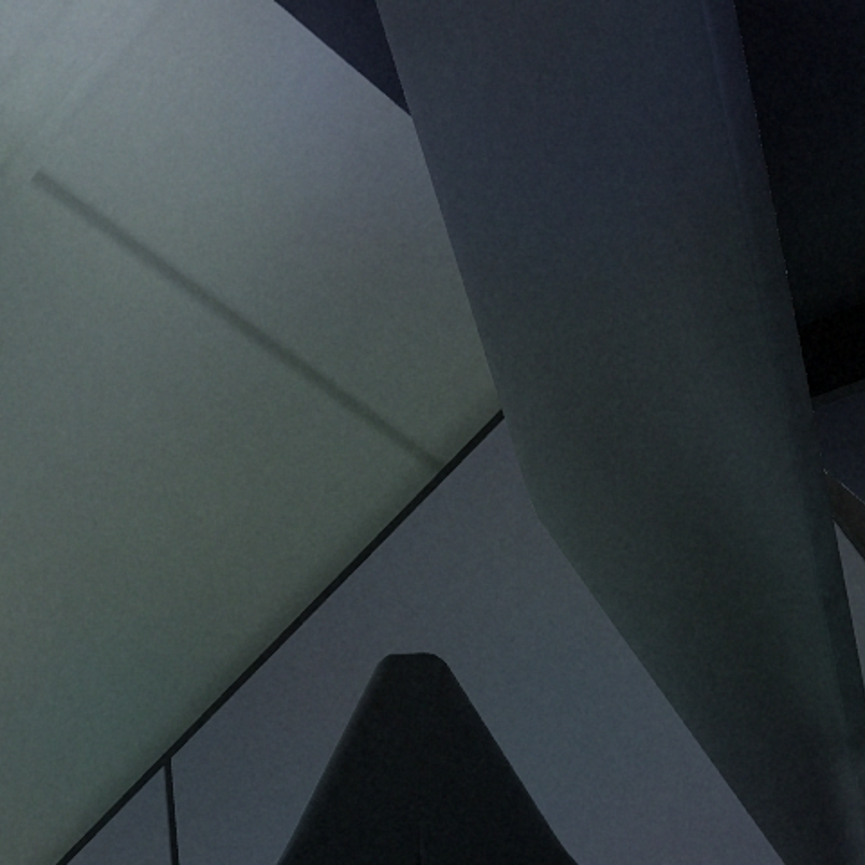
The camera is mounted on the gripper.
Tell me whether the spot at <856, 20> is left or right of the end effector. -> right
Do we move right or left to line up with the spot at <608, 514>? -> right
Relative to the TCP, is the spot at <734, 534> off to the right? -> yes
How far forward must the end effector still travel before its fingertips draw level with the spot at <856, 20>? Report lengths in cm. Just the number. -> 14.2
How far forward must the end effector still travel before its fingertips draw level with the spot at <734, 534>? Report lengths in cm. Just the number. -> 2.7
From the tips of the fingers, how far forward along the approach axis is the spot at <608, 514>? Report lengths in cm. Just the number. -> 6.7
